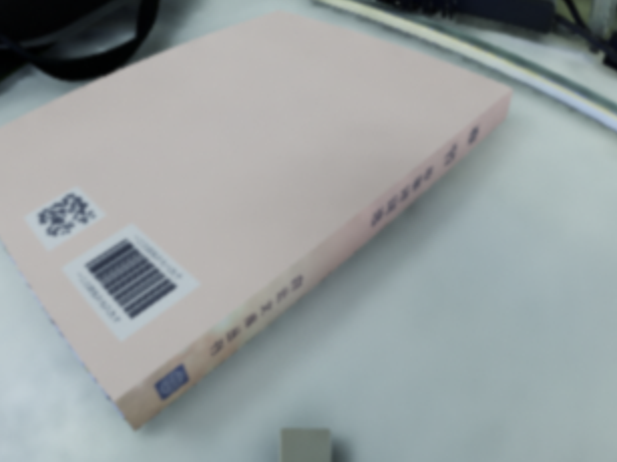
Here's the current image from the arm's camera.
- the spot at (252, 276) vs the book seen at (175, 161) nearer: The spot at (252, 276)
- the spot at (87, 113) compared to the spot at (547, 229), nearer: The spot at (547, 229)
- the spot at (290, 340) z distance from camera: 5.2 inches
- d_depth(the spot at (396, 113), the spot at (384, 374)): 2.5 inches
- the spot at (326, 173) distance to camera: 6.3 inches
